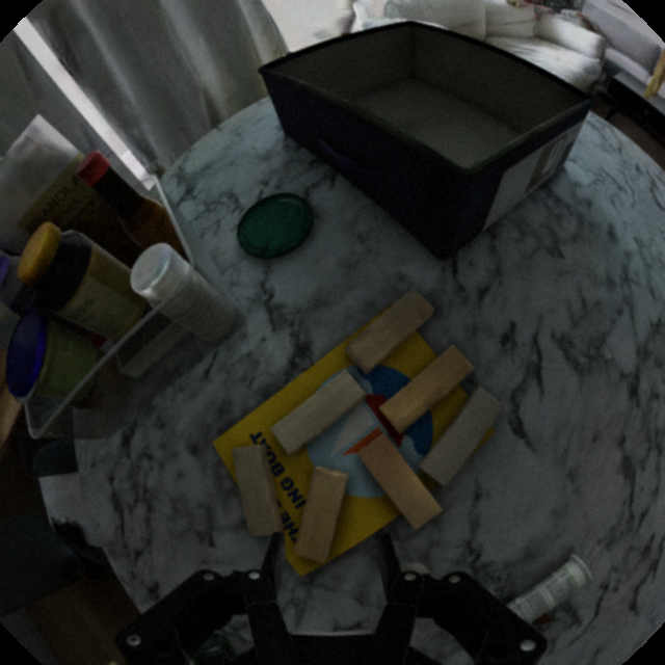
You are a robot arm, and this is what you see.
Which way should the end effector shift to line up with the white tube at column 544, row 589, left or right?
right
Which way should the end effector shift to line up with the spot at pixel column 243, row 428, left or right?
left
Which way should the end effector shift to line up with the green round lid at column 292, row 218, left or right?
left
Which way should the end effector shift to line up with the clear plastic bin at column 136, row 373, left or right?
left
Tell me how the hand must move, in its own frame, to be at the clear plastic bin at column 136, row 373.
165 mm left, 93 mm up, 66 mm forward
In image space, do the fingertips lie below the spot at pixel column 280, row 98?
yes
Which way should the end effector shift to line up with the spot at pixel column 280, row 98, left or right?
left
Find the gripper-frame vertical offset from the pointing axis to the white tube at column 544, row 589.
90 mm down
